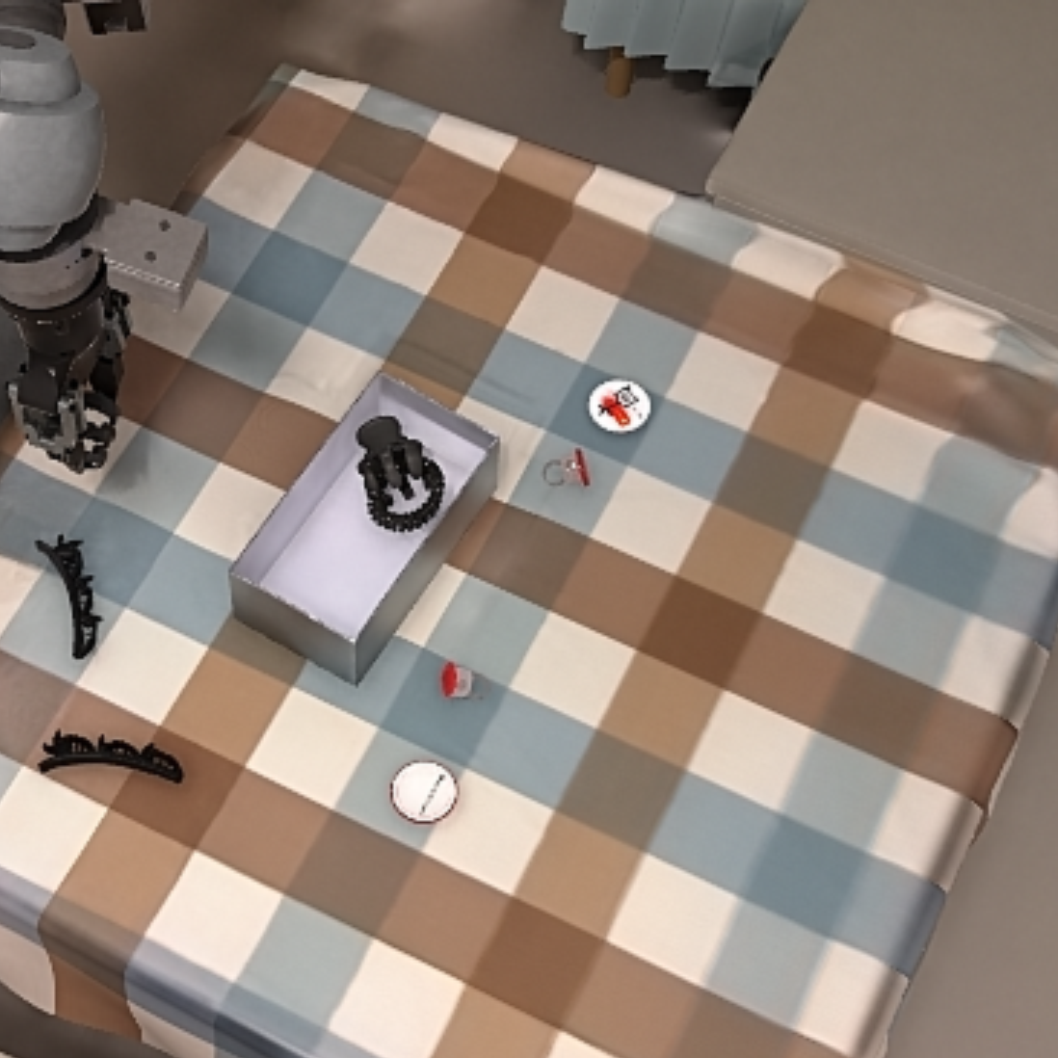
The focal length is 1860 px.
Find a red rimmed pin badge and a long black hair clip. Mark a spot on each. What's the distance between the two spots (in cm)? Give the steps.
Red rimmed pin badge: pixel (426, 787), depth ≈ 120.4 cm
Long black hair clip: pixel (65, 755), depth ≈ 120.0 cm
Gap in the image plane ≈ 23.5 cm
Depth gap = 120.4 - 120.0 = 0.4 cm
Total distance = √(gap in the image plane² + depth gap²) = √(23.5² + 0.4²) = 23.5 cm
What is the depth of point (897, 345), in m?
1.359
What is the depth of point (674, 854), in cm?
119.0
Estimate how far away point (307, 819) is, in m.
1.197
